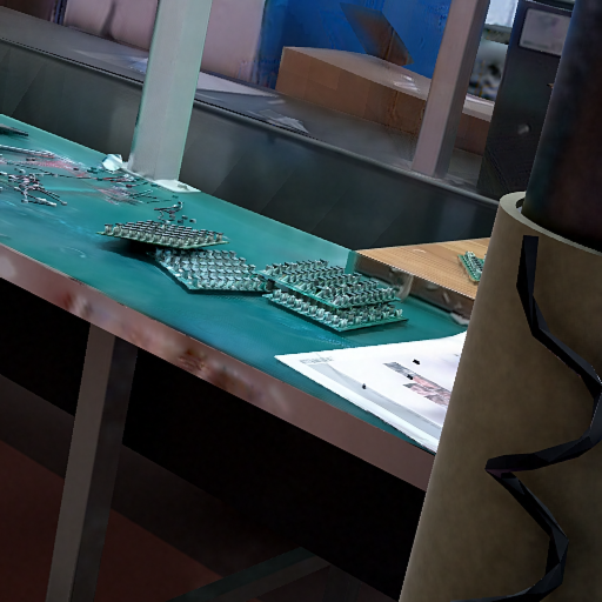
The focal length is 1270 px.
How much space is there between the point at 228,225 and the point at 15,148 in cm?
26.9

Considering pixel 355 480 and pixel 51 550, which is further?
pixel 51 550

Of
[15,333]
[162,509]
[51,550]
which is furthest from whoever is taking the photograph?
[162,509]

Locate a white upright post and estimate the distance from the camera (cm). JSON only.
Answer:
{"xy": [167, 75], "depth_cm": 129.3}

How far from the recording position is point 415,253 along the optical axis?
115.2 centimetres

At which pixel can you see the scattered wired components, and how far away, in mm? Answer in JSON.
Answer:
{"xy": [25, 179], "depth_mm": 1216}

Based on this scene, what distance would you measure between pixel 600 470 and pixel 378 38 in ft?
6.87

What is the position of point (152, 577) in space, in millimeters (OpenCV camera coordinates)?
(-244, 454, 2085)

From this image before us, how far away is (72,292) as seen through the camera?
3.131 ft

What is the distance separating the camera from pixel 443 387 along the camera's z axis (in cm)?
88.3

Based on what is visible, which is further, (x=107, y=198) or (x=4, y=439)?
(x=4, y=439)

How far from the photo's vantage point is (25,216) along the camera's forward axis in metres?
1.10

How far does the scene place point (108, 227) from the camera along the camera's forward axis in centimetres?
105.2

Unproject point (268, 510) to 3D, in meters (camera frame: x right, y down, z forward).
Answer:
(-0.033, 0.213, 1.294)

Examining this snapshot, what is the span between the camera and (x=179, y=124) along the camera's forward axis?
1321 mm

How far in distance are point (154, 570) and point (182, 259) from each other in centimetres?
118.4

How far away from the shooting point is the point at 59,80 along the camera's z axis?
2.18 m

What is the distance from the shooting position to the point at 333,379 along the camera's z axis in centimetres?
85.2

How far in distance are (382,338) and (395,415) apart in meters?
0.17

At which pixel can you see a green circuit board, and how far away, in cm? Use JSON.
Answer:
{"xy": [329, 281], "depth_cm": 101.6}
